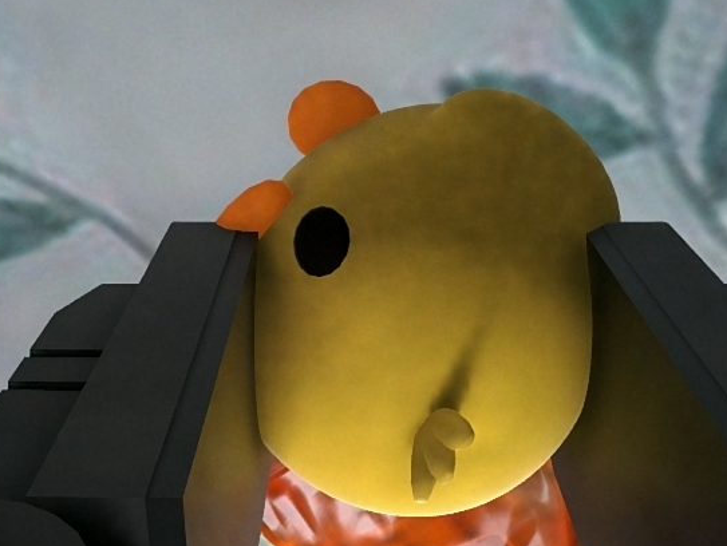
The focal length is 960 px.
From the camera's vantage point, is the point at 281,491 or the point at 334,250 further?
the point at 281,491

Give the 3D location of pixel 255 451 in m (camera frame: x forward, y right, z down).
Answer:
(0.068, -0.008, 0.013)

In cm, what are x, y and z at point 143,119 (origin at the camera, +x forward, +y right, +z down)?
(13.8, -3.2, -2.2)

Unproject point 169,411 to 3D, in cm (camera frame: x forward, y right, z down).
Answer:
(4.6, -0.9, 0.7)

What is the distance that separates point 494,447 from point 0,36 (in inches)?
3.94

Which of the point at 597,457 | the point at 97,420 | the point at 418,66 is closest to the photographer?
the point at 97,420

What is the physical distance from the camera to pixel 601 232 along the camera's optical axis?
6.9 cm

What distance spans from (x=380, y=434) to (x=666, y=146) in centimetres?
9.4

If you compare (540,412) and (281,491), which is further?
(281,491)

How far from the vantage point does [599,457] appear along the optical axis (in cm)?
6.6

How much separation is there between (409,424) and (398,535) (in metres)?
0.099

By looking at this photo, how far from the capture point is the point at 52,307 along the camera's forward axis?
0.523 ft

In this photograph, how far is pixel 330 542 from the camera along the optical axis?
15.8cm

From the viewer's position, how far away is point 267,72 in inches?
5.29

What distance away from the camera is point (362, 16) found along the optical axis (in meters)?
0.130

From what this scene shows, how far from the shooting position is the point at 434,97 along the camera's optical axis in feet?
0.448

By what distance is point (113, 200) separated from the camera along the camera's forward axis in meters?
0.146

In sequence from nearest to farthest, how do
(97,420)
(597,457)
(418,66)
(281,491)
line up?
(97,420), (597,457), (418,66), (281,491)

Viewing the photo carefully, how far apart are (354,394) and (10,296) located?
0.372 ft

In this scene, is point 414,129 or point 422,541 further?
point 422,541

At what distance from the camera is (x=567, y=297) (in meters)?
0.065

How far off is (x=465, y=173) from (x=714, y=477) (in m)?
0.027

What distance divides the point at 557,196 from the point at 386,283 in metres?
0.015
